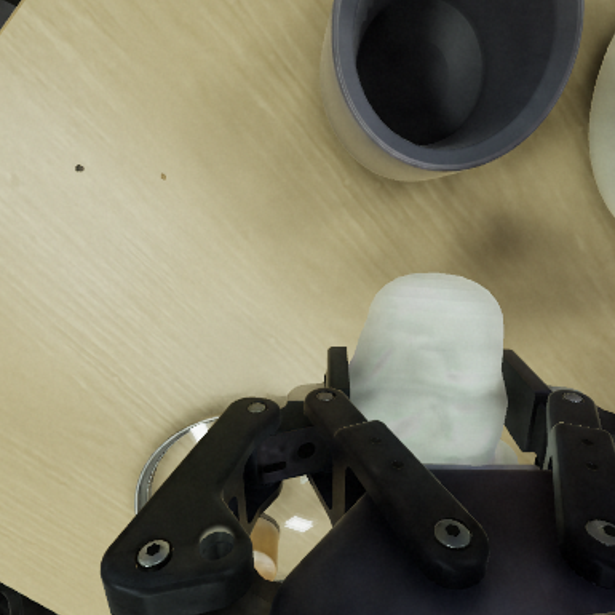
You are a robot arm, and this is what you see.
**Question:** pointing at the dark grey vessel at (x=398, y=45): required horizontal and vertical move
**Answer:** Left: 0.1 inches, then up: 5.0 inches

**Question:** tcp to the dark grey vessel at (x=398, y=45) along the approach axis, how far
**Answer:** About 3.5 inches

